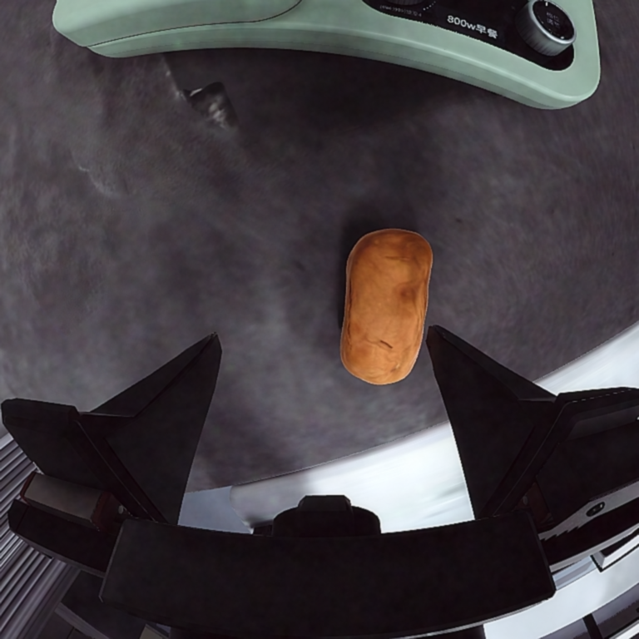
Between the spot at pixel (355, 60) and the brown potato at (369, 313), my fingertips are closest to the brown potato at (369, 313).
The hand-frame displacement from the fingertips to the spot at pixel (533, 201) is 6 inches right, 2 inches up and 4 inches forward.
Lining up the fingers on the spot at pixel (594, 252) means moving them 8 inches right and 1 inch up.
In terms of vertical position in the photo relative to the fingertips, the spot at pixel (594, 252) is further up.
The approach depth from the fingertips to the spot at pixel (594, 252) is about 3 inches.
